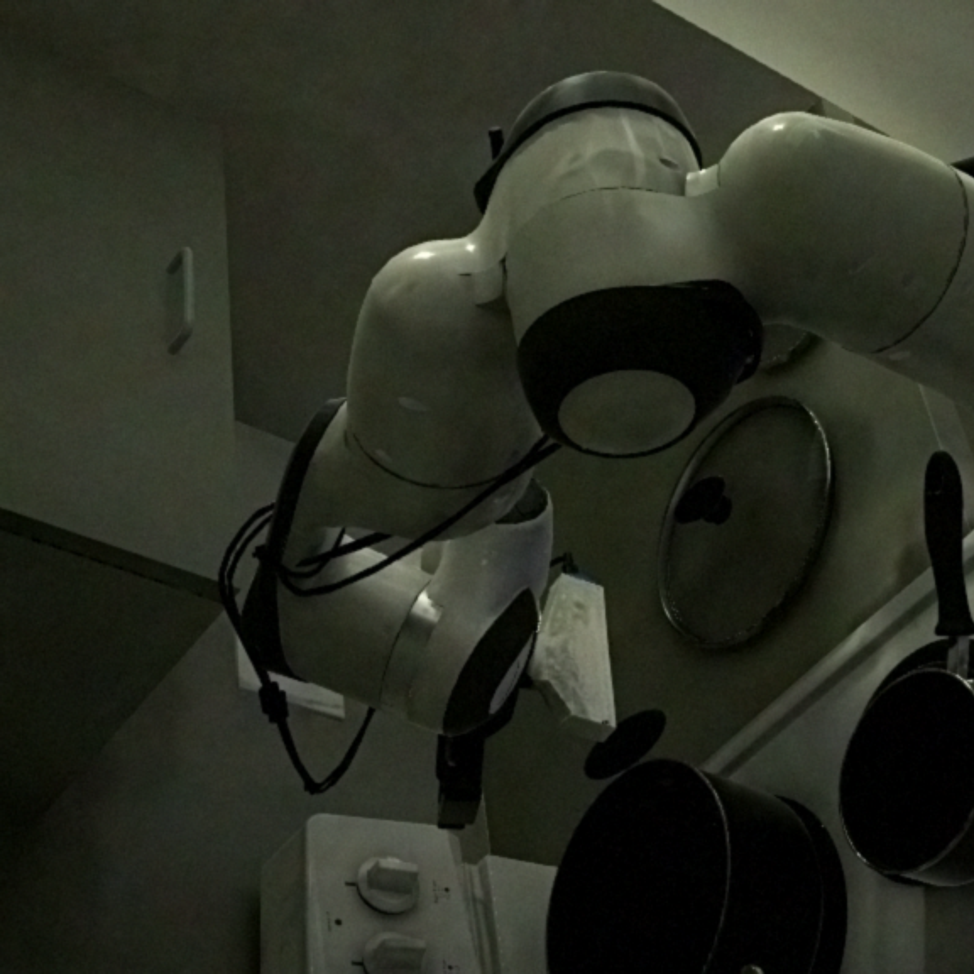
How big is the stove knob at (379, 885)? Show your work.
Actual span: about 5.2 cm
Edges: (357, 885), (418, 885)
Span in pixels = 418 - 357 = 61 px
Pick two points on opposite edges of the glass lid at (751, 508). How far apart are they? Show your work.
Actual span: about 23.1 cm
Edges: (686, 640), (804, 404)
Span in pixels = sqrt((804 - 686)^2 + (640 - 404)^2) = 264 px
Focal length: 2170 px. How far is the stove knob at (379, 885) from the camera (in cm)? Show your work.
Depth = focal length * actual span / span in pixels = 2170 * 5.2 / 61 = 185.0 cm
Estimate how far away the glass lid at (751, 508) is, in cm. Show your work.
Depth = focal length * actual span / span in pixels = 2170 * 23.1 / 264 = 189.9 cm
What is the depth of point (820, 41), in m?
2.422
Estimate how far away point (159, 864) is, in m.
1.804
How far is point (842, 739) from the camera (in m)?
1.721
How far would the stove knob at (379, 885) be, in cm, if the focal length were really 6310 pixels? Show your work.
Depth = focal length * actual span / span in pixels = 6310 * 5.2 / 61 = 537.9 cm
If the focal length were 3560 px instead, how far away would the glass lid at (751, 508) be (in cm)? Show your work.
Depth = focal length * actual span / span in pixels = 3560 * 23.1 / 264 = 311.5 cm
